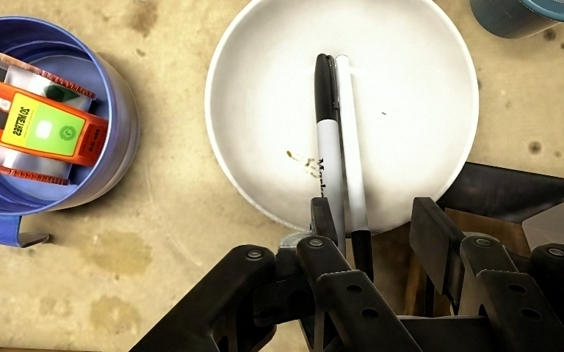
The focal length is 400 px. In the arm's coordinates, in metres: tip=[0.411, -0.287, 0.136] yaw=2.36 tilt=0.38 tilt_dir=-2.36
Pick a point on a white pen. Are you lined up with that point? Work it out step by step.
White pen: pixel (355, 177)
Spot straight below the gripper: (352, 213)
Error right in the image ~ 0.003 m
Error up in the image ~ 0.018 m
Image right, in the arm's axes = (cos(yaw), sin(yaw)) = (cos(2.36), sin(2.36)) = (-0.710, 0.704)
Image up, in the arm's axes = (-sin(yaw), cos(yaw)) = (-0.704, -0.710)
Move = error right * image right + error up * image up = 0.003 * (-0.710, 0.704) + 0.018 * (-0.704, -0.710) = (-0.015, -0.011) m
Target = tip + move = (0.411, -0.287) + (-0.015, -0.011) = (0.396, -0.298) m
Distance to move = sqrt((-0.015)**2 + (-0.011)**2) = 0.019 m
Lined up (within 0.02 m)? 0.019 < 0.02, so yes
